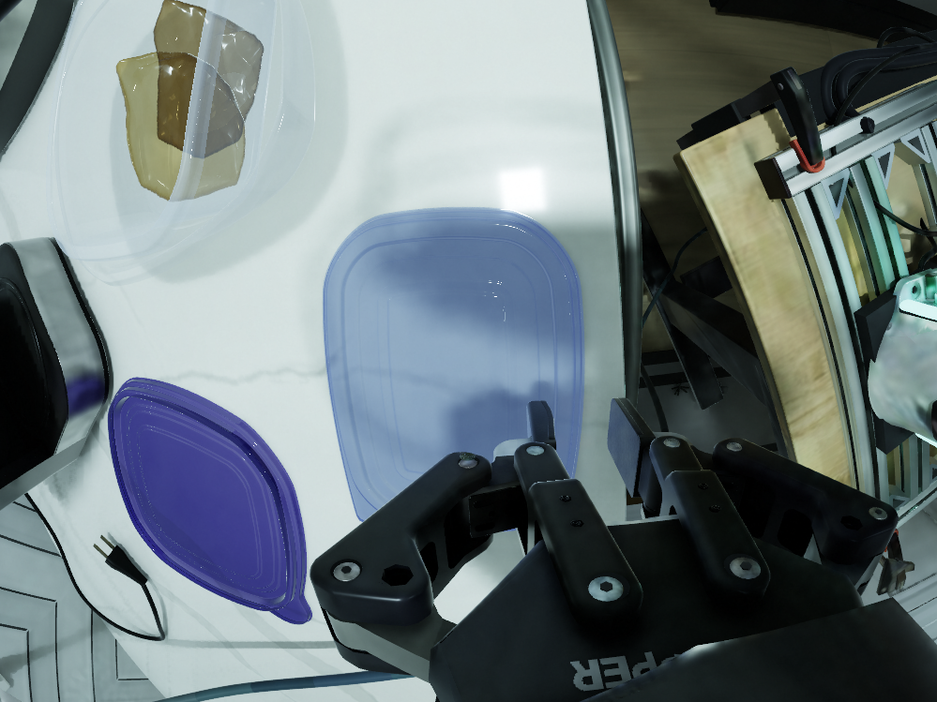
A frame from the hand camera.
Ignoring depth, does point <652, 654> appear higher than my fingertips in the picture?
No.
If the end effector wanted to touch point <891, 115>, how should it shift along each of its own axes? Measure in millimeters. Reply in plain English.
The TCP reaches point <891, 115> after a tool-frame translation of 351 mm to the right, 214 mm up and 161 mm forward.
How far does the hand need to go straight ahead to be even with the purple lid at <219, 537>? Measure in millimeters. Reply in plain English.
The along-axis distance from the fingertips to the purple lid at <219, 537> works out to 48 mm.
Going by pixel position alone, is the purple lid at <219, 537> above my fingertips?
No.
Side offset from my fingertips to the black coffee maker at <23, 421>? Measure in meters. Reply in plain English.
Seen from the wrist camera, the black coffee maker at <23, 421> is offset from the fingertips by 0.389 m to the left.
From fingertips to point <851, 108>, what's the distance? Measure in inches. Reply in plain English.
Right now, point <851, 108> is 16.2 in from the gripper tips.
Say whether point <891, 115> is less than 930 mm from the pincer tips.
yes
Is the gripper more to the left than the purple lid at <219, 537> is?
no
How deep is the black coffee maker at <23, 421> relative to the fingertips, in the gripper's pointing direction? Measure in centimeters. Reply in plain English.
The forward distance from the fingertips along the gripper's axis to the black coffee maker at <23, 421> is 2.0 cm.
